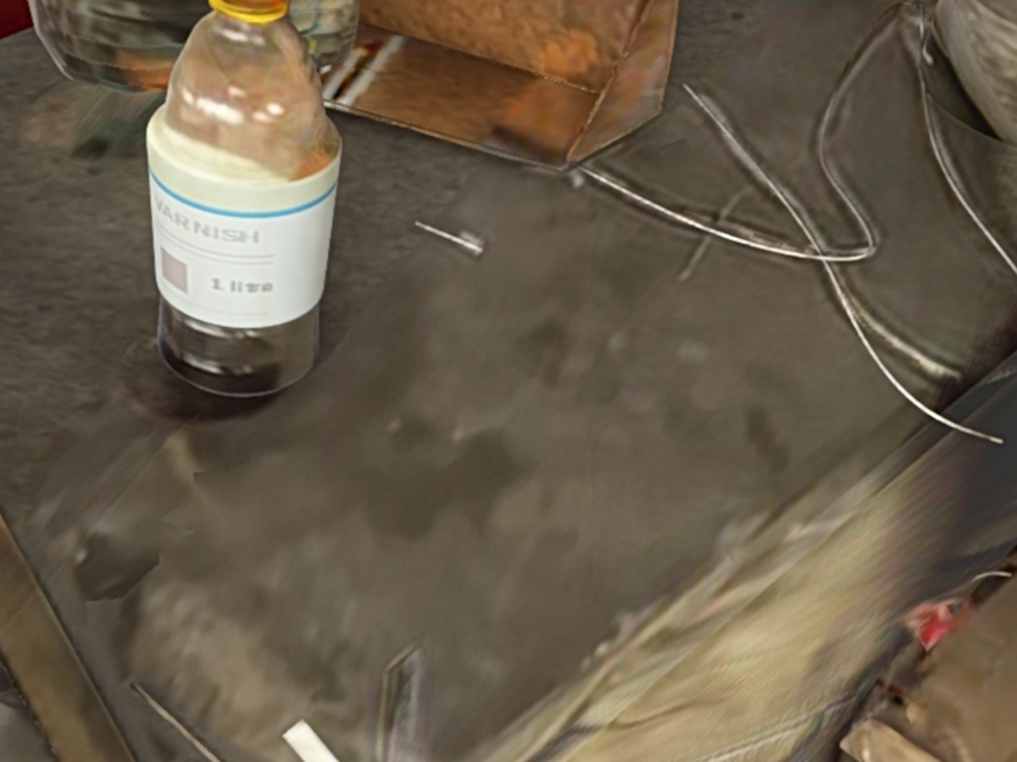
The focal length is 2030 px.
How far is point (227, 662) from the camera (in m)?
0.94
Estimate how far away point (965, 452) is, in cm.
130.7
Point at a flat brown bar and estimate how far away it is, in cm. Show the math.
Position in the image: (87, 720)
Opposite edges: (8, 674), (68, 641)
Apparent span = sqrt((68 - 8)**2 + (674 - 641)**2) = 68 px
Real span ~ 3.2 cm
Distance from the camera = focal length * real span / apparent span = 2030 * 3.2 / 68 = 95.5 cm
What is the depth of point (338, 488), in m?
1.04
